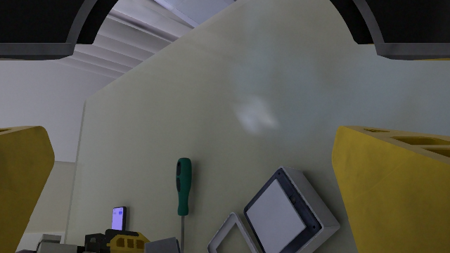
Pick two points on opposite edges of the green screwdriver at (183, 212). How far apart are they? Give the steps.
True size ≈ 15.9 cm
Edge pixels: (183, 157), (183, 249)
Apparent size = 249 − 157 = 92 px
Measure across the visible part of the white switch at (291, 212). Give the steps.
True size ≈ 9.0 cm
Edge pixels: (255, 238), (317, 194)
Apparent size = √((317 − 255)² + (238 − 194)²) = 76 px
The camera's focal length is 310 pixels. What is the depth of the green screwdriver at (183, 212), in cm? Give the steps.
Distance from the camera = focal length × true size / apparent size = 310 × 15.9 / 92 = 53.6 cm
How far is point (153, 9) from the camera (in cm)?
156.2
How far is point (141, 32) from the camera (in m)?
1.94
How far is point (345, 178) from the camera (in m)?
0.10
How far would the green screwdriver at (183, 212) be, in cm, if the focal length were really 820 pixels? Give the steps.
Distance from the camera = focal length × true size / apparent size = 820 × 15.9 / 92 = 141.7 cm
